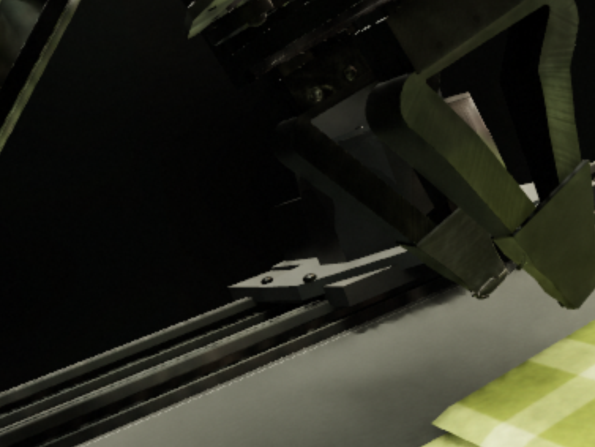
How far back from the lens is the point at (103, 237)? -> ~71.5 centimeters.
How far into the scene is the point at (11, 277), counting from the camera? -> ~68.7 centimeters.
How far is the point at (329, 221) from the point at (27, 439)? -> ~20.5 centimeters.
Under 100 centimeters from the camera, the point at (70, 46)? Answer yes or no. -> Yes.
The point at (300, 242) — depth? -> ~70.8 centimeters.
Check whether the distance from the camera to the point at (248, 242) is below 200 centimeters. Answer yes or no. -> Yes.
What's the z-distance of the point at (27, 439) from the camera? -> ~48.1 centimeters.
